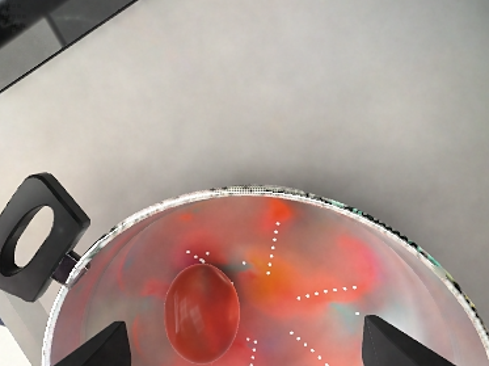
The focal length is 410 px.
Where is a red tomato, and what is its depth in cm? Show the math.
Pixel: (202, 329)
Edge pixels: (201, 263), (201, 364)
Apparent span = 364 - 263 = 101 px
Physical span ≈ 6.8 cm
Distance from the camera = focal length × physical span / apparent span = 410 × 6.8 / 101 = 27.6 cm
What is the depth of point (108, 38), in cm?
32.2
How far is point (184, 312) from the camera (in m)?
0.27
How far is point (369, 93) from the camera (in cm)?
30.3
